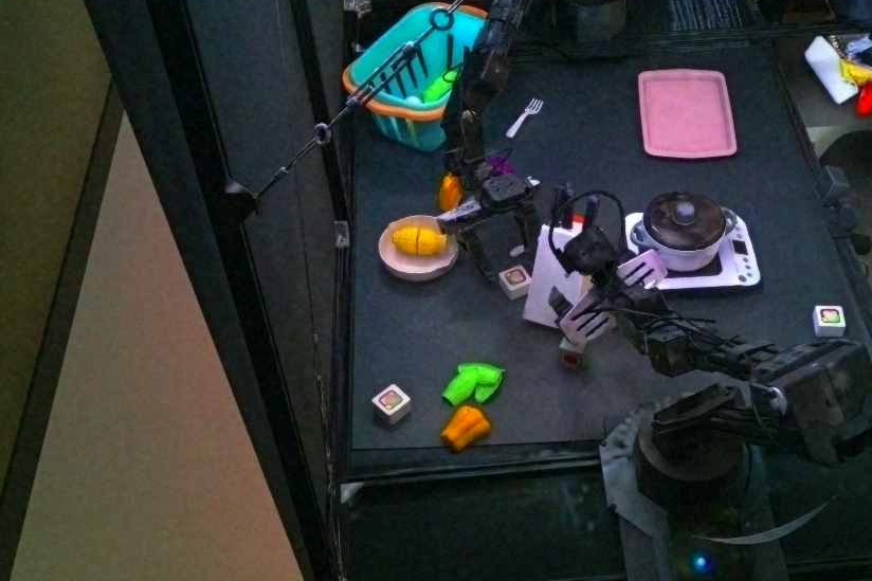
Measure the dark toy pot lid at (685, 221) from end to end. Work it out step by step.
Actual size ≈ 11.6 cm
Edge pixels: (643, 221), (725, 221)
Apparent size = 725 − 643 = 82 px
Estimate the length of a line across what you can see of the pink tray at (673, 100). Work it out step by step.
Actual size ≈ 15.2 cm
Edge pixels: (641, 117), (731, 109)
Apparent size = √((731 − 641)² + (117 − 109)²) = 90 px
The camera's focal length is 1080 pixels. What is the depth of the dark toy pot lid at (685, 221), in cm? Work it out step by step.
Depth = focal length × actual size ÷ apparent size = 1080 × 11.6 ÷ 82 = 152.8 cm
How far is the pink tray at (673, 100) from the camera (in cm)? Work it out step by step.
Depth = focal length × actual size ÷ apparent size = 1080 × 15.2 ÷ 90 = 182.4 cm
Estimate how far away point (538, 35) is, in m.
1.916
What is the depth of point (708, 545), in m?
1.207
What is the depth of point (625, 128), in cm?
179.5
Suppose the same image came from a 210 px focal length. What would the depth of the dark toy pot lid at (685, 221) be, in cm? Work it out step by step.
Depth = focal length × actual size ÷ apparent size = 210 × 11.6 ÷ 82 = 29.7 cm
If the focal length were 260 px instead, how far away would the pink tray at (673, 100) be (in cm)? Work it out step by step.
Depth = focal length × actual size ÷ apparent size = 260 × 15.2 ÷ 90 = 43.9 cm
